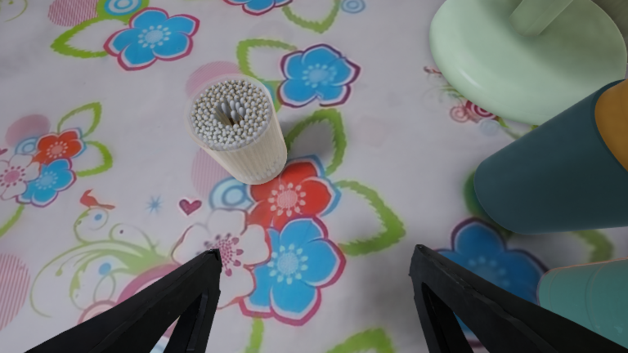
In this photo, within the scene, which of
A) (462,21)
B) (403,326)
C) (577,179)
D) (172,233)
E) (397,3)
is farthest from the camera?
(397,3)

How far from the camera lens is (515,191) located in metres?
0.154

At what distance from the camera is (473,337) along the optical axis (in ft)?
0.536

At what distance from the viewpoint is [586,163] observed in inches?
4.41

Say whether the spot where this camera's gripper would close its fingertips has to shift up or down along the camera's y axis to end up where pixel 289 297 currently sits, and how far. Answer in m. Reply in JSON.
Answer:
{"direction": "down", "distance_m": 0.055}

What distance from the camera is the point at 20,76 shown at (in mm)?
239

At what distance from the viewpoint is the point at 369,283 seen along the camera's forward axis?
175 mm

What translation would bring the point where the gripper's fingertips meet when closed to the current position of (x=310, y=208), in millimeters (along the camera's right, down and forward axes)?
(-3, -7, 99)

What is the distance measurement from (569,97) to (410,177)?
0.156 metres

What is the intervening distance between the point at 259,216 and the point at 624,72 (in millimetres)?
350

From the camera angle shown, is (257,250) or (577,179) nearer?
(577,179)

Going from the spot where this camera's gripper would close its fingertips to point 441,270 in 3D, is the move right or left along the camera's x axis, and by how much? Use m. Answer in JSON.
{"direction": "right", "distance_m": 0.038}

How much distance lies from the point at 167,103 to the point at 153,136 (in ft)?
0.117

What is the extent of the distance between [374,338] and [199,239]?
149 millimetres

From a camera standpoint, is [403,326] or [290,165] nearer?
[403,326]

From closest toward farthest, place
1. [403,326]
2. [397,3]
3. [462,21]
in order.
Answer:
[403,326]
[462,21]
[397,3]

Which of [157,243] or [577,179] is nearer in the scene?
[577,179]

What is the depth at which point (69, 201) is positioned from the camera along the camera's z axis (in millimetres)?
196

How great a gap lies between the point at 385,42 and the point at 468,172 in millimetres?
158

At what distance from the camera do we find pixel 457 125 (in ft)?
0.715

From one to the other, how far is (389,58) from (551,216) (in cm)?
19.0

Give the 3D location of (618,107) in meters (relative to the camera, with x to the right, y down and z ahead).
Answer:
(0.130, -0.030, 0.101)

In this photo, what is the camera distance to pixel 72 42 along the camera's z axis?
25.3 centimetres

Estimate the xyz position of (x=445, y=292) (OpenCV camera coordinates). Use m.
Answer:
(0.038, 0.034, 0.069)

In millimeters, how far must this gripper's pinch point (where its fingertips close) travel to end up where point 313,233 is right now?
93

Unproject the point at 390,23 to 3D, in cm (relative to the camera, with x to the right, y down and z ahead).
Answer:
(8.4, -16.9, 25.9)

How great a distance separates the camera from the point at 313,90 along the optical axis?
23.1 cm
